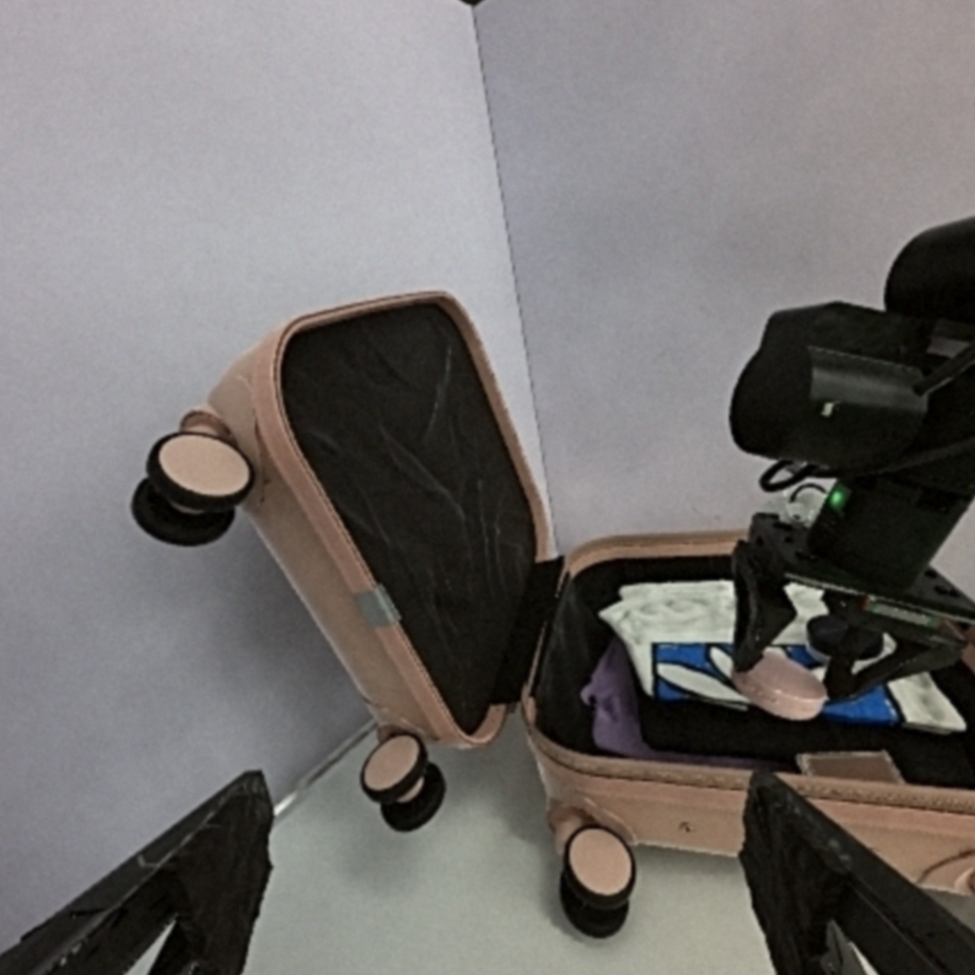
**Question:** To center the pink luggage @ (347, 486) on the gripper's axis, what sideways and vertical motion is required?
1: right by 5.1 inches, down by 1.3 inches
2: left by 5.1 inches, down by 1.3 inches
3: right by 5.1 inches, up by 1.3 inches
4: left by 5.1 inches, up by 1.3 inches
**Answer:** 2

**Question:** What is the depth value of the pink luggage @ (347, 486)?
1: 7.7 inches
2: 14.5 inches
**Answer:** 2

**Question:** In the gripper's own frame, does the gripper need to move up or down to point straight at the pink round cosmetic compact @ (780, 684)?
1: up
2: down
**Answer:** 2

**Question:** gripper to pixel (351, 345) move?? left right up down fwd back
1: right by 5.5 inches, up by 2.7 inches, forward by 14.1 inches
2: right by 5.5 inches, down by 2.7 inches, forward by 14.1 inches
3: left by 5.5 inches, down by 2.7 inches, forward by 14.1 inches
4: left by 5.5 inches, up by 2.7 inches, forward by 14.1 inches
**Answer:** 4

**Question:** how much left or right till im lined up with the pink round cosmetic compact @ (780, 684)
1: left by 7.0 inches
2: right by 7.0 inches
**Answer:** 2

